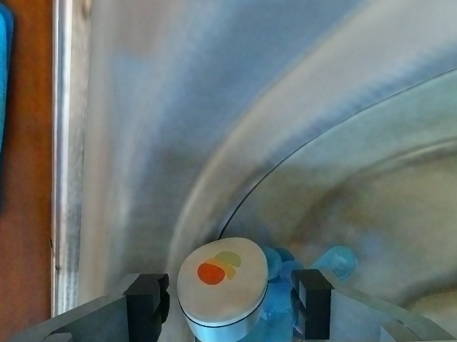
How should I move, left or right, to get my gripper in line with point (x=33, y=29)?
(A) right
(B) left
B

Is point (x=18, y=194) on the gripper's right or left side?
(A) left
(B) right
A

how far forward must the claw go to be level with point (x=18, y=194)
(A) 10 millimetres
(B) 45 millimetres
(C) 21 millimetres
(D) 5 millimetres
B

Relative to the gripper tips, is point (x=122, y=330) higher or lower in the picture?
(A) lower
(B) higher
A

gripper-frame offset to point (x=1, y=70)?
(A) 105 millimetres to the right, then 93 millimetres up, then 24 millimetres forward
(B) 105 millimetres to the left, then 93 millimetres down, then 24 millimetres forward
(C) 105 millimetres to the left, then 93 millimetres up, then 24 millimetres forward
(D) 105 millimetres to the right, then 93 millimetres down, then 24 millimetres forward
C

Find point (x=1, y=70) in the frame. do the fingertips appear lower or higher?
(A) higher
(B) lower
B

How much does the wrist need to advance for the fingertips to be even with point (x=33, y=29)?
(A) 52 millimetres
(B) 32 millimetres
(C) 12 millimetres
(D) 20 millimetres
B

